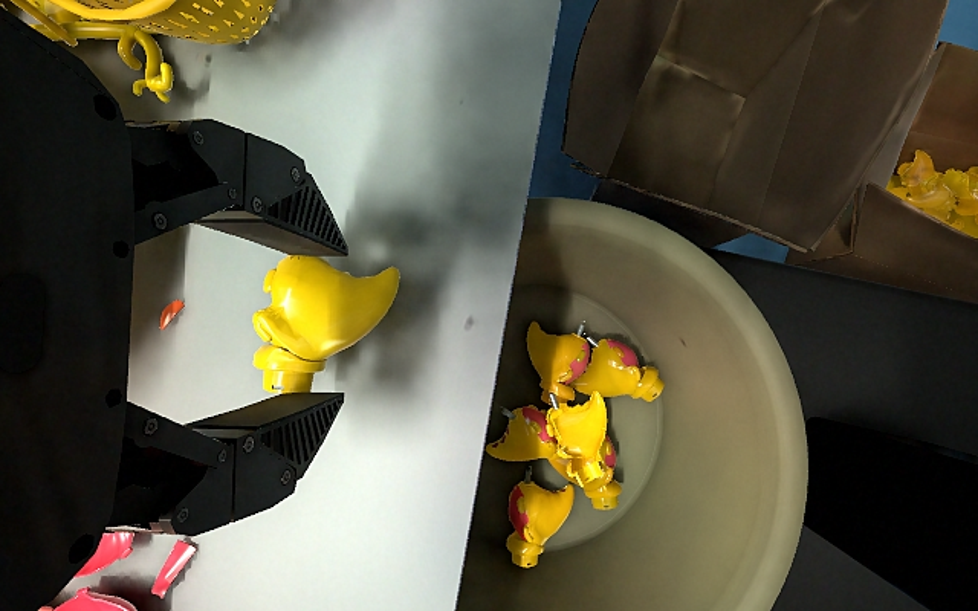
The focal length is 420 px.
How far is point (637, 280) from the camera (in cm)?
32.1
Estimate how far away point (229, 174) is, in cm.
11.8
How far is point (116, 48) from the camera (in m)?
0.243
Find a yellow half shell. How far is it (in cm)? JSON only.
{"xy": [301, 313], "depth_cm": 18.8}
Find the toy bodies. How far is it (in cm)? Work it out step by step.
Location: (569, 364)
Opposite edges: (558, 336), (558, 402)
Apparent size = 402 - 336 = 66 px
Actual size ≈ 6.0 cm
Distance from the camera = focal length * actual size / apparent size = 420 * 6.0 / 66 = 38.2 cm
